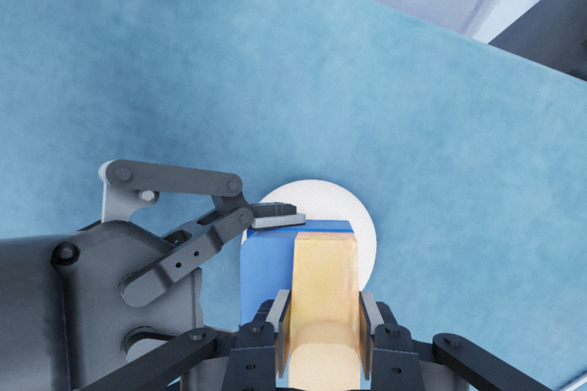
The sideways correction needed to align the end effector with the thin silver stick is 9.0 inches right.
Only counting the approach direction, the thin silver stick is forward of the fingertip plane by 4.9 inches.
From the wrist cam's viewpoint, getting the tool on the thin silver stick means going down.
